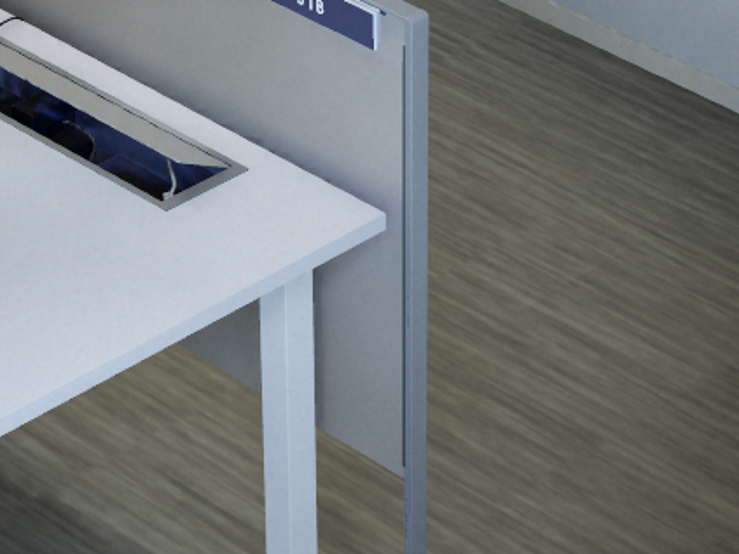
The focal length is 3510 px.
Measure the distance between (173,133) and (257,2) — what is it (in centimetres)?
21.6

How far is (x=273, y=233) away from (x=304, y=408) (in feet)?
1.150

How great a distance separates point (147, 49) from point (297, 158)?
28.9 centimetres

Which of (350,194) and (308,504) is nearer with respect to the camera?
(350,194)

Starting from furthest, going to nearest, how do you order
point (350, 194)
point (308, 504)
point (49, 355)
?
point (308, 504)
point (350, 194)
point (49, 355)

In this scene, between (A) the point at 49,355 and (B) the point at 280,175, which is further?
(B) the point at 280,175

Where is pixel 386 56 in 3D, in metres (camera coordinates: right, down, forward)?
(0.021, -0.267, 4.260)

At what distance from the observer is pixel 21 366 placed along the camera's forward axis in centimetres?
406.2

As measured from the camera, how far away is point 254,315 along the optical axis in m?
4.685

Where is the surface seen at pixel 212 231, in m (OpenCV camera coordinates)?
(-0.193, -0.056, 4.304)

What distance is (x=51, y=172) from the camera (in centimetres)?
442.3

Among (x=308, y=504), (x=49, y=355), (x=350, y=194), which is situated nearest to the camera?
(x=49, y=355)

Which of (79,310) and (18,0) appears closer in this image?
(79,310)

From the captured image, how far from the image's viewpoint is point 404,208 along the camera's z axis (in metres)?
4.352

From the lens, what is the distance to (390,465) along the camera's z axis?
15.074ft

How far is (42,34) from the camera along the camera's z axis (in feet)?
15.492

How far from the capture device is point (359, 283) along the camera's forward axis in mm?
4486

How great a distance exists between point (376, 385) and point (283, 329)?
0.509 feet

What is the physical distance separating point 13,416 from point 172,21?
762 mm

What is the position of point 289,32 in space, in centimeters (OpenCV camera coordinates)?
(-10.0, -30.5, 438.2)

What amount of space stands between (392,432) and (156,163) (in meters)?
0.468

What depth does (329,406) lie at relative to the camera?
182.75 inches

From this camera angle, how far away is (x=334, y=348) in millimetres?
4581
